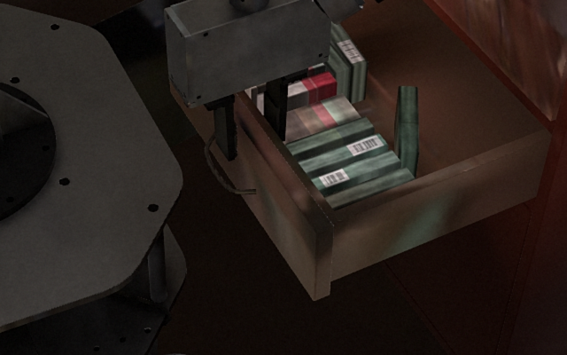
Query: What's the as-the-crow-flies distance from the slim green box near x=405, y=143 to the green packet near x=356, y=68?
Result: 0.12 metres
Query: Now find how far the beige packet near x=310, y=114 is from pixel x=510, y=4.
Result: 0.22 metres
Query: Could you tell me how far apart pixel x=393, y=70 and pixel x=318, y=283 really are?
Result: 0.31 metres
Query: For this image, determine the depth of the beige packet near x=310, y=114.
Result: 1.25 metres
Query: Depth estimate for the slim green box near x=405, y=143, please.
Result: 1.22 metres
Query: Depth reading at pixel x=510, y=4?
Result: 1.19 metres
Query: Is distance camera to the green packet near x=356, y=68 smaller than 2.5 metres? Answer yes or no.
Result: Yes
